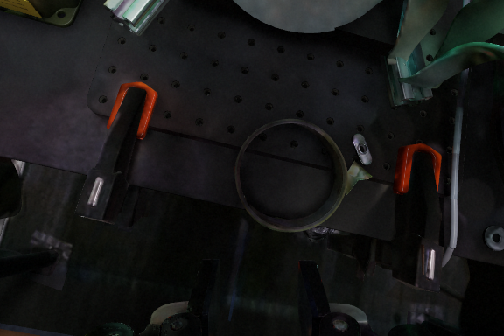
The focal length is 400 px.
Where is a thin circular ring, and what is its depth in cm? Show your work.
Position in the image: (318, 217)
Edges: (250, 135), (330, 215)
Apparent size = √((330 - 250)² + (215 - 135)²) = 113 px
Physical size ≈ 8.3 cm
Distance from the camera = focal length · physical size / apparent size = 400 · 8.3 / 113 = 29.4 cm
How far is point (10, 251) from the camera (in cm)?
103.8
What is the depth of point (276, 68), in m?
0.331
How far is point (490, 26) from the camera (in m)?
0.279
